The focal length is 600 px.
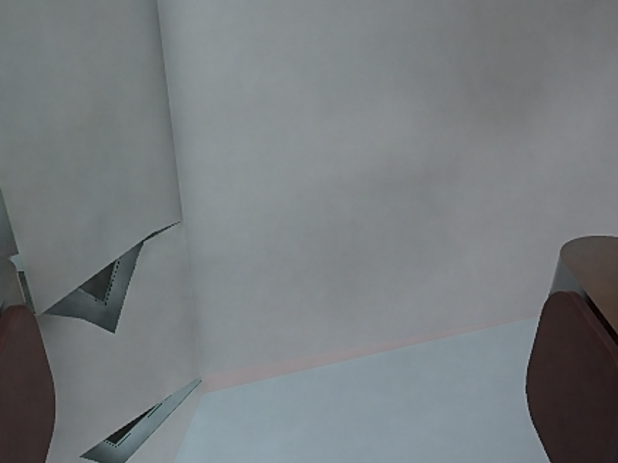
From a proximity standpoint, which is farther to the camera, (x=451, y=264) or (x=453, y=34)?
(x=451, y=264)

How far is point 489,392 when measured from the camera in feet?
0.738

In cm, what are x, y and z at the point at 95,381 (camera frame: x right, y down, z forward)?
(-5.6, 4.0, 15.3)

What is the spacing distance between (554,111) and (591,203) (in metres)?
0.038

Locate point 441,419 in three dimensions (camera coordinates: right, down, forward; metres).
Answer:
(0.049, 0.070, 0.223)

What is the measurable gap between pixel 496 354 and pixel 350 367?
5.5 centimetres

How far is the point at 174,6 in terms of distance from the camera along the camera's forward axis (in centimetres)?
13.8

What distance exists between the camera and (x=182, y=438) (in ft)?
0.634

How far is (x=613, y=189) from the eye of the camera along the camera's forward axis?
7.94 inches

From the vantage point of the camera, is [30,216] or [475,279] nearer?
[30,216]

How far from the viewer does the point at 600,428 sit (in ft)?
0.305

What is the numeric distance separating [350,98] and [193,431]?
117mm

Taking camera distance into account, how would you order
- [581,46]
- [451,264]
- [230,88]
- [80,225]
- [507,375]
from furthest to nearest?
1. [507,375]
2. [451,264]
3. [581,46]
4. [230,88]
5. [80,225]

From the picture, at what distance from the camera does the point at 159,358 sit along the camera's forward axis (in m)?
0.170

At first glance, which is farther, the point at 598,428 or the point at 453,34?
the point at 453,34

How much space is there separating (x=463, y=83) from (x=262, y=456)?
0.449ft

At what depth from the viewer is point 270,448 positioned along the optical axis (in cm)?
20.5

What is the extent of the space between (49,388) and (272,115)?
85mm

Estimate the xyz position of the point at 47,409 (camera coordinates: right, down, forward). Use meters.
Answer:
(-0.050, 0.034, 0.110)

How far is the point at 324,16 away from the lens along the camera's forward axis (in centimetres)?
15.0

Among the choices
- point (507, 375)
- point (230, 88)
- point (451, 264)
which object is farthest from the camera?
point (507, 375)

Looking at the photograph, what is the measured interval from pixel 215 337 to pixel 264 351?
18 mm

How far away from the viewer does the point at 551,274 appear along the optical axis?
21.1cm
